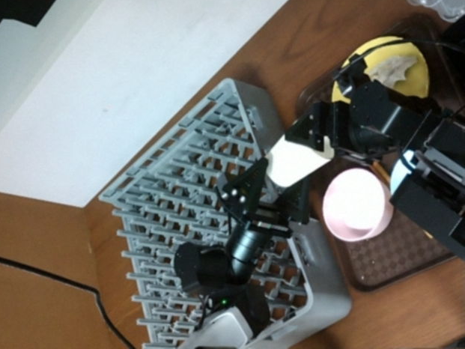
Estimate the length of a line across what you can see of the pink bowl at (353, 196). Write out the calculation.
True span ~ 12.0 cm
Opposite edges: (350, 169), (363, 238)
Span in the image = sqrt((363 - 350)**2 + (238 - 169)**2) = 70 px
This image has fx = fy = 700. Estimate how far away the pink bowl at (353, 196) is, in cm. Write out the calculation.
Distance from the camera = focal length * true span / span in the image = 700 * 12.0 / 70 = 120.0 cm
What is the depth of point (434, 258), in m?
1.081
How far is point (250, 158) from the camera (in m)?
1.391
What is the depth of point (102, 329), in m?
1.665
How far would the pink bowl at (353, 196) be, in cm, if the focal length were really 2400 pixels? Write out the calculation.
Distance from the camera = focal length * true span / span in the image = 2400 * 12.0 / 70 = 411.4 cm
